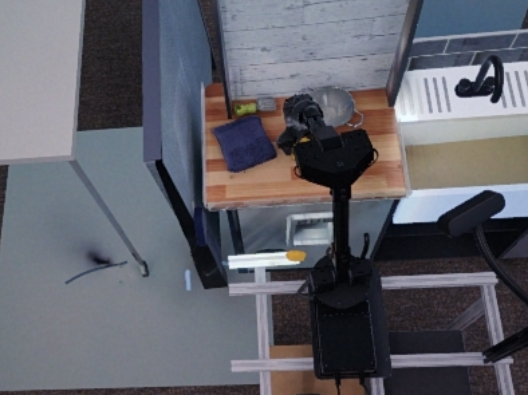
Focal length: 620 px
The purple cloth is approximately 10 cm in width.
